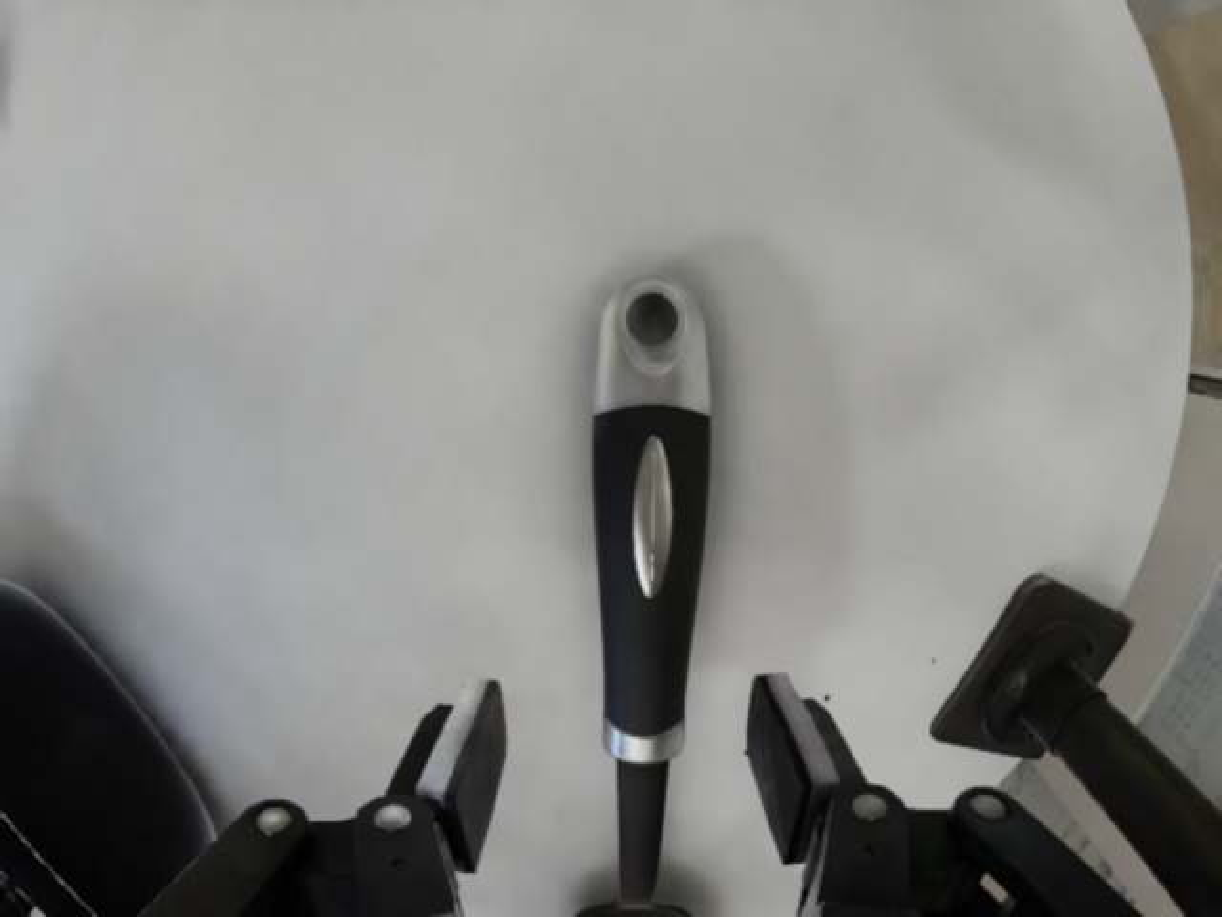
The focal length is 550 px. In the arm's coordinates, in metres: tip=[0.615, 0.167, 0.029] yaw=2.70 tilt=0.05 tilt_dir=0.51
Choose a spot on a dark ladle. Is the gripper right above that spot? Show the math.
Dark ladle: at (659, 432)
Going straight down, the gripper lands at: (626, 648)
Gap right in the picture ~ 0.007 m
Gap up in the picture ~ 0.054 m
Picture right, in the arm's axes = (cos(yaw), sin(yaw)) = (cos(2.70), sin(2.70)) = (-0.904, 0.427)
Picture up, in the arm's axes = (-sin(yaw), cos(yaw)) = (-0.427, -0.904)
Move = gap right * picture right + gap up * picture up = 0.007 * (-0.904, 0.427) + 0.054 * (-0.427, -0.904) = (-0.029, -0.046) m
New position = tip + move = (0.615, 0.167) + (-0.029, -0.046) = (0.586, 0.121) m
Distance to move = sqrt((-0.029)**2 + (-0.046)**2) = 0.054 m
Lined up (within 0.02 m)? 0.054 >= 0.02, so no
